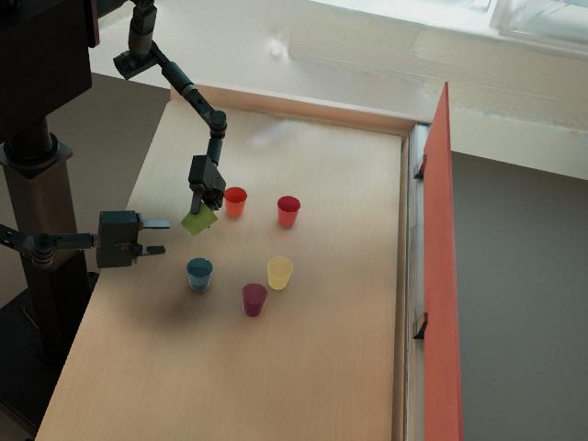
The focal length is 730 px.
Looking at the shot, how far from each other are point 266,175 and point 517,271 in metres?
1.45

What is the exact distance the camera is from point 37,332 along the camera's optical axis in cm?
259.2

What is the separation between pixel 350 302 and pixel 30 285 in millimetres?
982

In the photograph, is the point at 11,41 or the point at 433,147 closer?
the point at 11,41

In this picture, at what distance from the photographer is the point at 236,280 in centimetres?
224.9

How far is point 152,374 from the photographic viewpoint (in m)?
2.00

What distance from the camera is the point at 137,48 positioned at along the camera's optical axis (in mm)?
2080

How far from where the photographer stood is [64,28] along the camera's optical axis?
165.0 centimetres

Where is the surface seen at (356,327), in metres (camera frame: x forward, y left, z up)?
(2.180, -0.184, -0.318)

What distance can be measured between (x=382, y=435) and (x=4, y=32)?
1350 mm

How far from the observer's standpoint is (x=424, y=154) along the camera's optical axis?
2.56 meters

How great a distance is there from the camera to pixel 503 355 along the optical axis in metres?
3.08

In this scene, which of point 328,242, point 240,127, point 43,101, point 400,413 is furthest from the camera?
point 240,127

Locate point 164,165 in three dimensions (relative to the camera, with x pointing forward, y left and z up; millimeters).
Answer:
(2558, 452, 192)

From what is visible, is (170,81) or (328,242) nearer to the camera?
(170,81)

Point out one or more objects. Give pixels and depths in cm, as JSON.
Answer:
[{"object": "purple cup", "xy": [254, 307], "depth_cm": 210.5}, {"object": "green cup", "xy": [197, 222], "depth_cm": 198.5}, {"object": "red cup", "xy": [234, 199], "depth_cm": 244.2}, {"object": "pink cup", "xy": [288, 213], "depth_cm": 235.8}, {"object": "blue cup", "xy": [200, 275], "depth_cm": 219.8}, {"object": "yellow cup", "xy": [282, 272], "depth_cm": 226.3}]

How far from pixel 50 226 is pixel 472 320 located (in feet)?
6.27

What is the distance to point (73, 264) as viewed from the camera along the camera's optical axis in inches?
85.31
